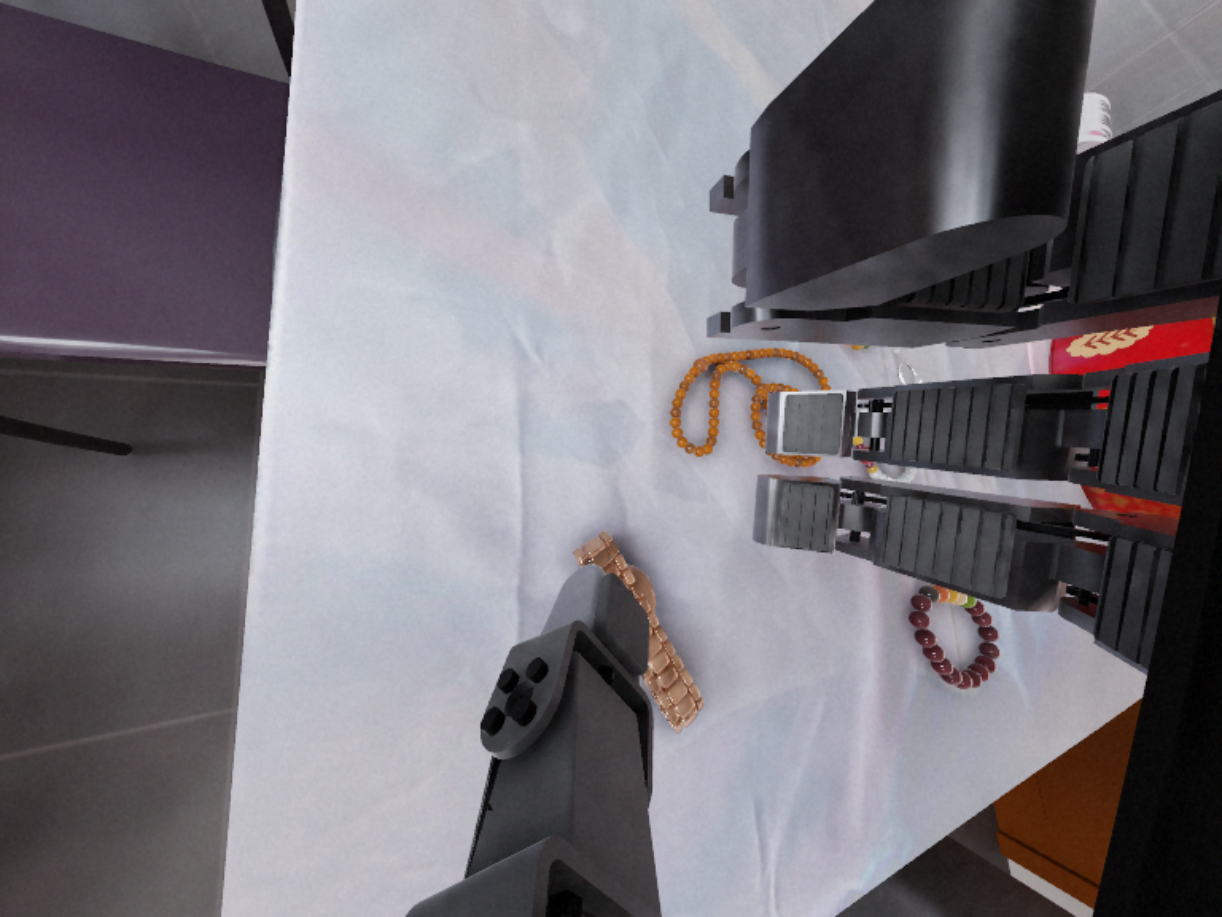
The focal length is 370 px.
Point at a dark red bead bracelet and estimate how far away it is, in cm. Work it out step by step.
Pixel: (980, 661)
Endpoints: (924, 585), (988, 681)
Size in the image = √((988 - 924)² + (681 - 585)²) = 115 px
Physical size ≈ 7.3 cm
Depth = focal length × physical size / size in the image = 370 × 7.3 / 115 = 23.5 cm
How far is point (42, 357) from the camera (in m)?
0.341
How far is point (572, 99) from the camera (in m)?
0.198
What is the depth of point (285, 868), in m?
0.107
